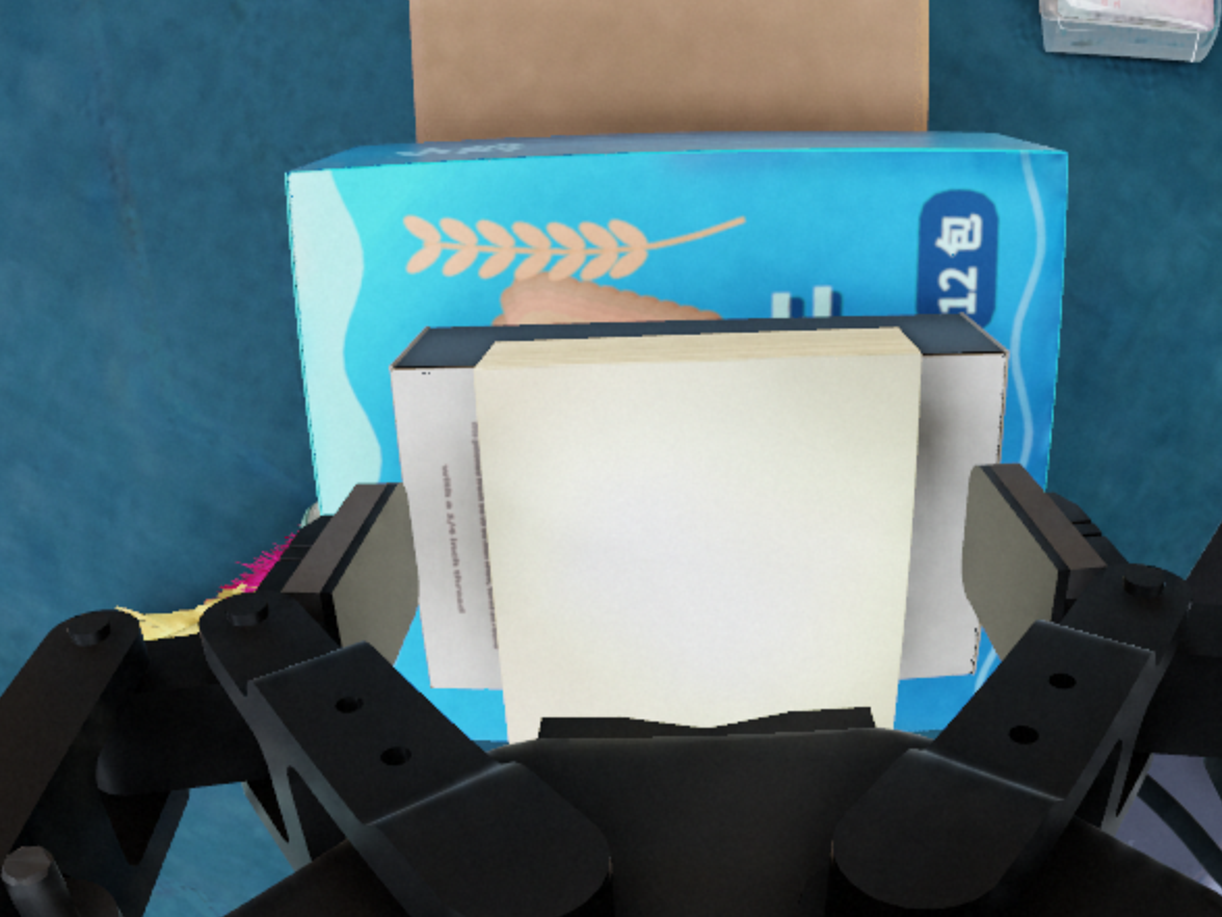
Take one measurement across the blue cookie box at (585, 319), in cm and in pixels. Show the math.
Real size ≈ 16.0 cm
Edges: (297, 330), (1061, 303)
Size in the image = √((1061 - 297)² + (330 - 303)²) = 764 px
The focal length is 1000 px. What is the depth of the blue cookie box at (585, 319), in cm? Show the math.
Depth = focal length · real size / size in the image = 1000 · 16.0 / 764 = 20.9 cm
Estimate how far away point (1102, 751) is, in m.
0.072
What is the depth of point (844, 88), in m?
0.236
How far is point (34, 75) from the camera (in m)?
0.394
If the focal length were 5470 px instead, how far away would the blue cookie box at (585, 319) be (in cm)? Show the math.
Depth = focal length · real size / size in the image = 5470 · 16.0 / 764 = 114.6 cm
